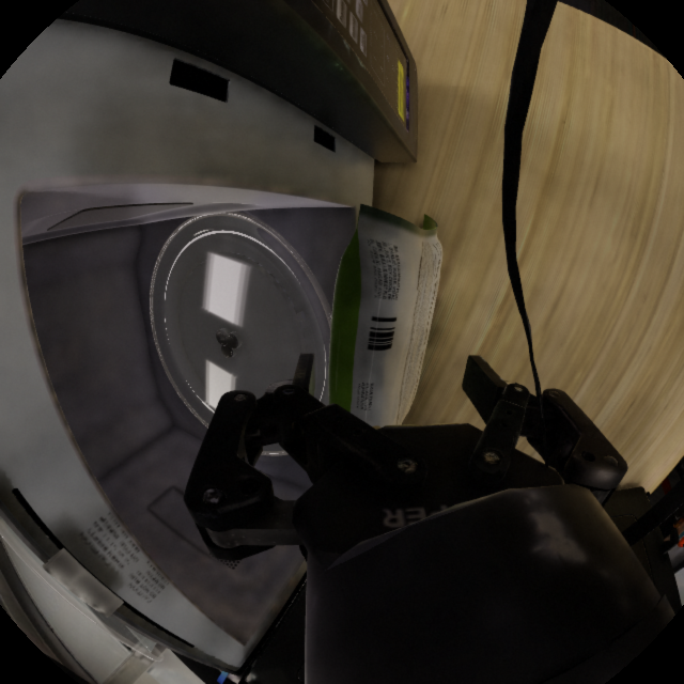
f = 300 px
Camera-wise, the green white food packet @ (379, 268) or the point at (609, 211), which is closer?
The green white food packet @ (379, 268).
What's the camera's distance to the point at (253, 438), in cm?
10.9 cm.
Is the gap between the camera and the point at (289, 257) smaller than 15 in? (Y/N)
Y.
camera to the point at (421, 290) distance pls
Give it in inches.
6.2 in.
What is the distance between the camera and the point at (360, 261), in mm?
122 mm.
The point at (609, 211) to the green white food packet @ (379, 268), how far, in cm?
19.8 cm.
